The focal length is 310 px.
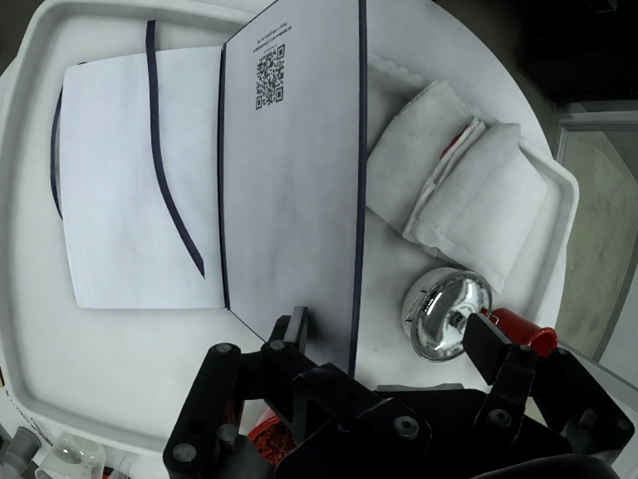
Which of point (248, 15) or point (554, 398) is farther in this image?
point (248, 15)

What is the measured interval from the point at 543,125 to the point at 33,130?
1768 mm

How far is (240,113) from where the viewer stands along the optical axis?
185mm

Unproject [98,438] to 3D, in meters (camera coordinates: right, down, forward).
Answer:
(-0.248, 0.224, 0.234)

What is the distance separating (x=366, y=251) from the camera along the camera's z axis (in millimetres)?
280

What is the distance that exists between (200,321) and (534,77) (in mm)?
1634

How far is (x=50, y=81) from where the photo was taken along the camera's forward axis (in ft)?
0.580

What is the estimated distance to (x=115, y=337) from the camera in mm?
242

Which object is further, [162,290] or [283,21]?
[162,290]

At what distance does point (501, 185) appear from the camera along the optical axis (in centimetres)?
27.1

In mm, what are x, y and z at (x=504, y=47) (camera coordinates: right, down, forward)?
(854, -881, 1049)

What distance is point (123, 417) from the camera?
0.261 meters

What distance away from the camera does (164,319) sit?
0.820ft

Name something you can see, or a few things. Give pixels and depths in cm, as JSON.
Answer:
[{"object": "white folded cloths", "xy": [447, 201], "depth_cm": 25.9}, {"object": "grey shaker", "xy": [35, 443], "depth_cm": 23.0}, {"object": "notebook", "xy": [296, 199], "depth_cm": 14.4}, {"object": "lidded container", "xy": [426, 281], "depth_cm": 28.0}]

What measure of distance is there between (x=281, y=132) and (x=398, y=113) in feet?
0.490

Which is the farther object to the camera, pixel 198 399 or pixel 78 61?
pixel 78 61

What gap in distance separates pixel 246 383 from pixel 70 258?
21.7 cm

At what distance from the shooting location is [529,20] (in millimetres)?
1048
